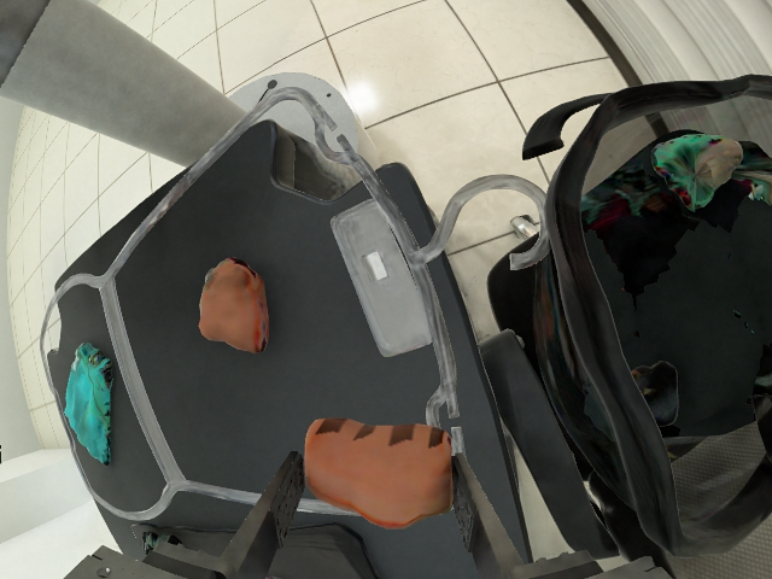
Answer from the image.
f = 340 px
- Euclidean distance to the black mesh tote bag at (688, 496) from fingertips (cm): 29.2
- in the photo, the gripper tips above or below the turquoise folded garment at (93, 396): below
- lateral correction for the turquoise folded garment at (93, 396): left
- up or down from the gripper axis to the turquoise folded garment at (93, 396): down
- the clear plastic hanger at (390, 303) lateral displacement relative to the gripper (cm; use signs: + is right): 0.8
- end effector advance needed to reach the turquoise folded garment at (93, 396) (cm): 15.8
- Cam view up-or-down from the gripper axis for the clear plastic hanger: up
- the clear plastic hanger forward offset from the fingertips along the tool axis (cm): 9.3
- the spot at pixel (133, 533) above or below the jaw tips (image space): below
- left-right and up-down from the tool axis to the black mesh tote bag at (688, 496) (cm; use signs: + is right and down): [27.7, 9.1]
